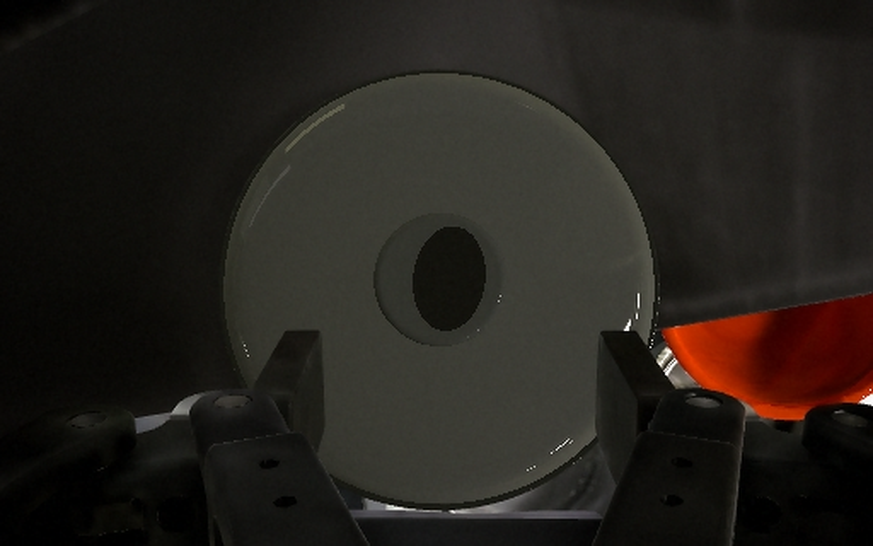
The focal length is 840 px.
- jaw tip to the point at x=815, y=340 distance (centimetres): 26.8
- gripper advance to level with the point at x=684, y=335 (centimetres): 19.9
- fingertip-to-point at x=790, y=405 distance (centimetres): 22.5
- the point at x=684, y=335 side relative to gripper (left/right): right
